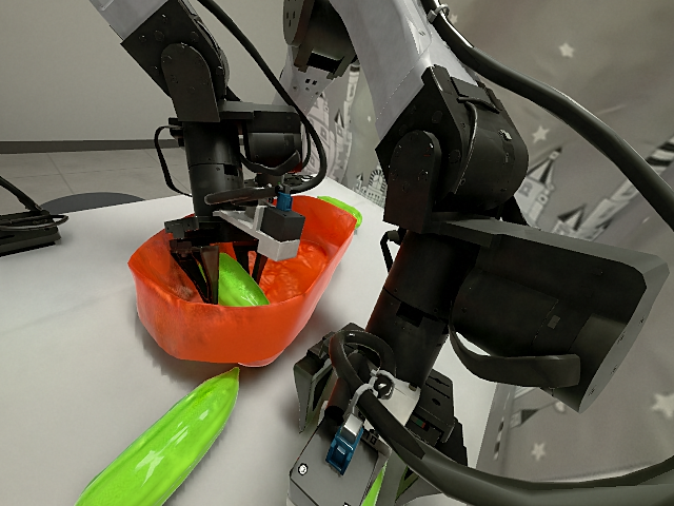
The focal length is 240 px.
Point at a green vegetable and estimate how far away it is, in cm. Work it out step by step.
Position in the image: (179, 444)
Opposite edges: (148, 428), (190, 473)
Apparent size = sqrt((190 - 148)**2 + (473 - 428)**2) = 62 px
Physical size ~ 4.5 cm
Distance = focal length * physical size / apparent size = 240 * 4.5 / 62 = 17.4 cm
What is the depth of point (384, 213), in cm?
16.3
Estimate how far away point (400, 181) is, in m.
0.147
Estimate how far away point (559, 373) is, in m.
0.088
